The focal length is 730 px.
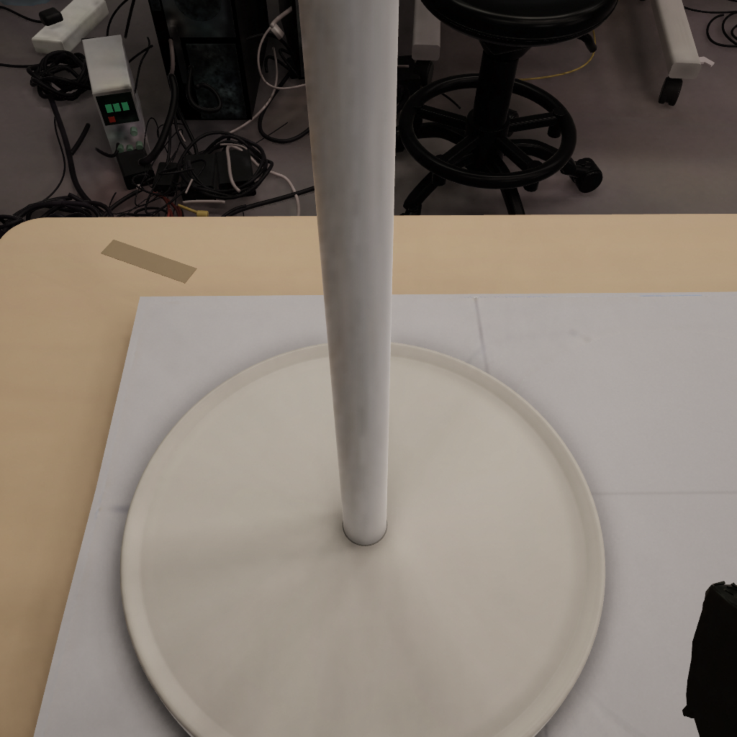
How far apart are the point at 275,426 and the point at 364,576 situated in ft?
0.285

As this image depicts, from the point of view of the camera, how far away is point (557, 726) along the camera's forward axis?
0.941 ft

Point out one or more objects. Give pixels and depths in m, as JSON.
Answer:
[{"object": "white hook stand", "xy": [418, 523], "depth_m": 0.323}]

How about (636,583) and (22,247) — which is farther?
(22,247)

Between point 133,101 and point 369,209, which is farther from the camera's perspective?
point 133,101

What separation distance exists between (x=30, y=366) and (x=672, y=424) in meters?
0.348

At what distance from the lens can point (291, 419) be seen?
357 millimetres

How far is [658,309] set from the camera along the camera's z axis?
16.46 inches

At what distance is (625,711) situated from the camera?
29.0 centimetres

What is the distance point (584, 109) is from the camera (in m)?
1.625

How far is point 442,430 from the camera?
35.4 centimetres

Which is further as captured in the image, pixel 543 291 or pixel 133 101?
pixel 133 101

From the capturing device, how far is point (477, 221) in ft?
1.604

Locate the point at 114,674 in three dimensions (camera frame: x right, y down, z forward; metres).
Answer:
(-0.103, 0.124, 0.296)

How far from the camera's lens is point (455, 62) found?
172.6 cm

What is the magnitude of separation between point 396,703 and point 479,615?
4.9 cm

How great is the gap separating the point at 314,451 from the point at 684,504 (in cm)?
17.6

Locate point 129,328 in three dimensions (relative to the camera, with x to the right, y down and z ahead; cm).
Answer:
(-14.0, -2.3, 43.0)
